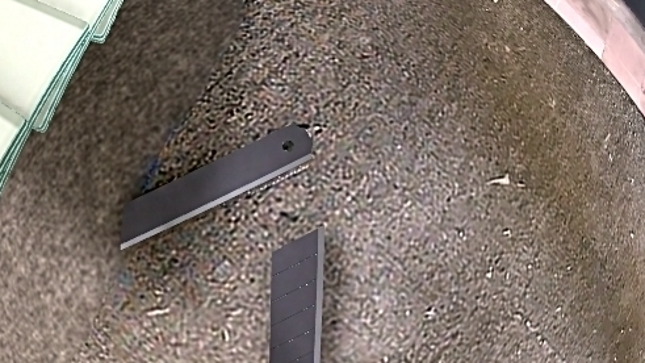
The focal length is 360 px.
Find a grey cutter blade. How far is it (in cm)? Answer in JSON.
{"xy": [301, 361], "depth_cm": 11.0}
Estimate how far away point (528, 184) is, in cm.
15.4
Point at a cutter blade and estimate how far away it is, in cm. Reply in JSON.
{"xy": [171, 195], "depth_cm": 15.0}
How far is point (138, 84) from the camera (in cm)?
16.8
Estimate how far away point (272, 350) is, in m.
0.11
